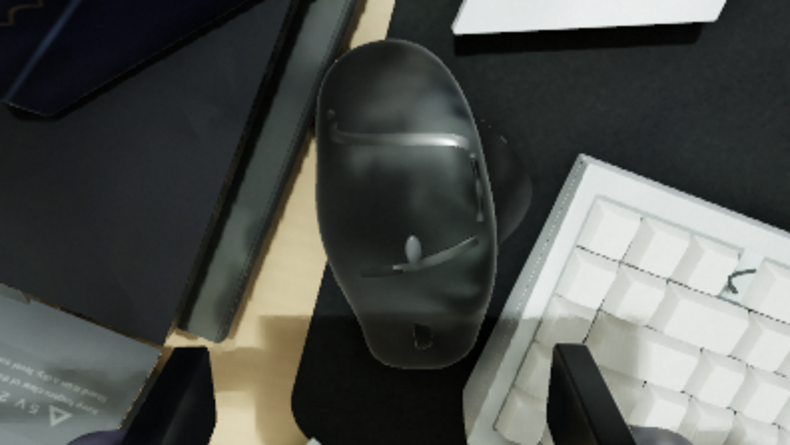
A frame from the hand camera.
Jaw opening for the black computer mouse at (407, 266), in centimetres? Answer in JSON. -> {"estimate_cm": 8}
What's the depth of the black computer mouse at (407, 266) in this frame, in centimetres? Answer in JSON. -> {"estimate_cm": 22}
